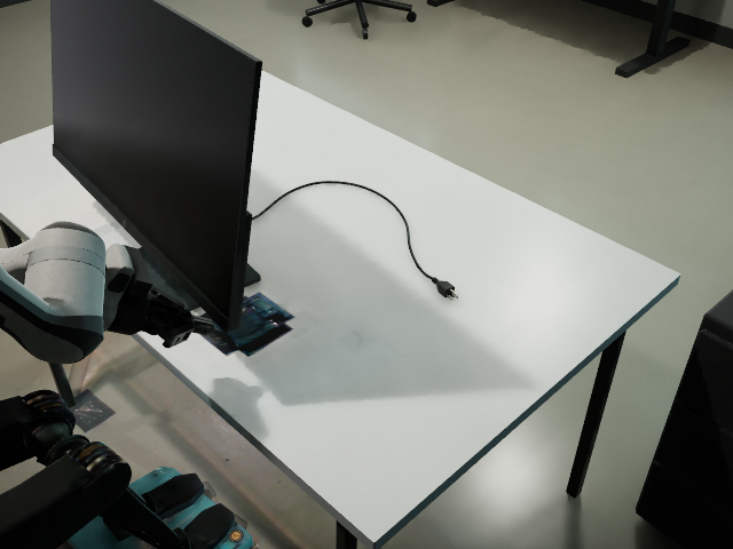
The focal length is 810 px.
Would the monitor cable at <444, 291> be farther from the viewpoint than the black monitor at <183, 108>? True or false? true
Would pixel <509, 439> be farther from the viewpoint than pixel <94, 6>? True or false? true
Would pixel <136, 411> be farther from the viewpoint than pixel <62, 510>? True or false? true
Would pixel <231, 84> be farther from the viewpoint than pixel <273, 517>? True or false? false
